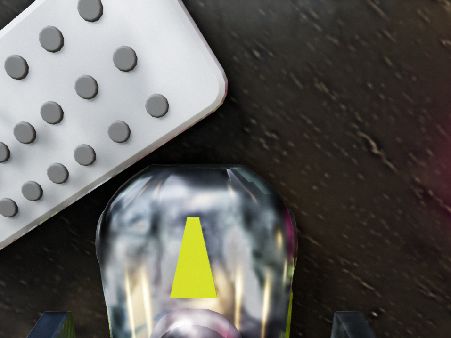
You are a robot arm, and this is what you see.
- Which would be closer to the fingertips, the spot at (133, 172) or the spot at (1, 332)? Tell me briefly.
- The nearer one: the spot at (133, 172).
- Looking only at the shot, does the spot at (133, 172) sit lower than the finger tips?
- No.
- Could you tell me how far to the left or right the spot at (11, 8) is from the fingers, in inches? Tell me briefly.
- 1.9 inches left.
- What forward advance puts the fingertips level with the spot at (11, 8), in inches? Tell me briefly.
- Approx. 0.3 inches.
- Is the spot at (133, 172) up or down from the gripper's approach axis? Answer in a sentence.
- It's up.
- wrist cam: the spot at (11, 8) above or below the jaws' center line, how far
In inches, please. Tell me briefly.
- About 3.5 inches up.
